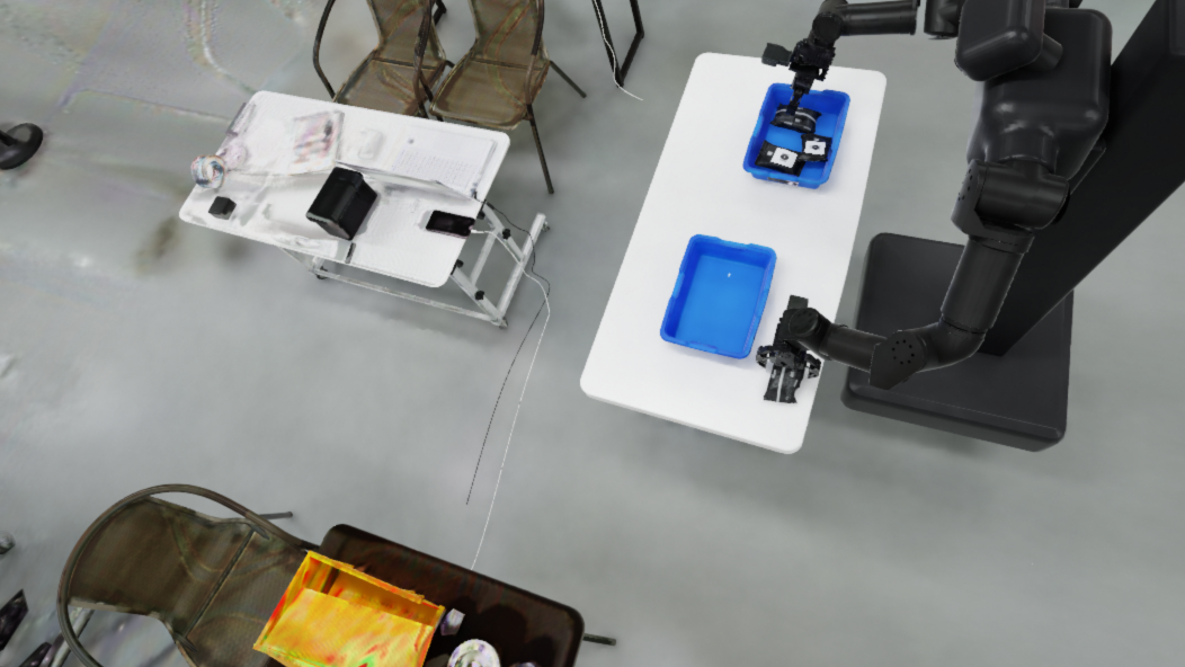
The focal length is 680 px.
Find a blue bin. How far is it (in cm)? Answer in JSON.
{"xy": [704, 287], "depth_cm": 187.9}
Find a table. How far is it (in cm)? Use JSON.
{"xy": [380, 234], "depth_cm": 226.4}
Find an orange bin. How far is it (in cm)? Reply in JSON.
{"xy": [328, 645], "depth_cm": 157.5}
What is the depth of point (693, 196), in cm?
201.1
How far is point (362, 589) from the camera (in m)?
1.743
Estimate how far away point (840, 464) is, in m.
2.343
